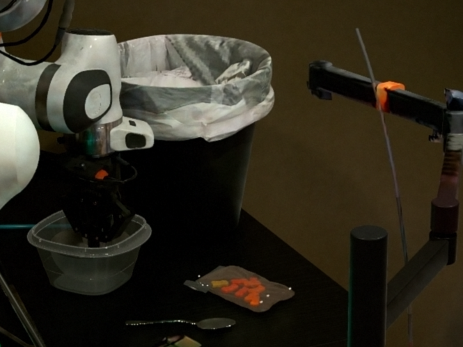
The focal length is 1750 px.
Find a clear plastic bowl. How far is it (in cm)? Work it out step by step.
Pixel: (81, 269)
Edges: (37, 250), (137, 256)
Apparent span = sqrt((137 - 37)^2 + (256 - 250)^2) = 100 px
Real span: about 14.9 cm
Depth = focal length * real span / apparent span = 1750 * 14.9 / 100 = 260.8 cm
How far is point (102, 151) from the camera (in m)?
2.53
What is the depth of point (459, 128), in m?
2.03
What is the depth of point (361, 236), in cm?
163.3
